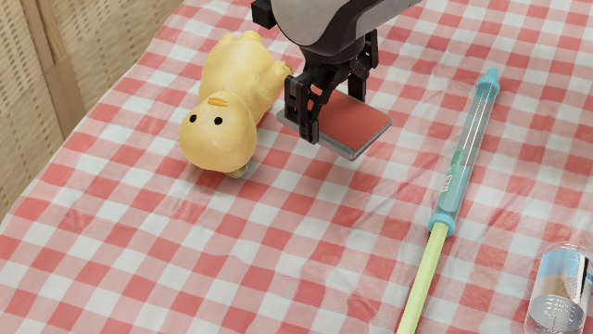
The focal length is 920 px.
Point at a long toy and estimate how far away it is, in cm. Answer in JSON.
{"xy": [453, 182], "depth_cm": 111.5}
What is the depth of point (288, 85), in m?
1.018
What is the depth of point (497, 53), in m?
1.338
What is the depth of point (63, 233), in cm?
112.4
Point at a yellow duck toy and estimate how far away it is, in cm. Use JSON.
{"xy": [224, 146], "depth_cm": 111.7}
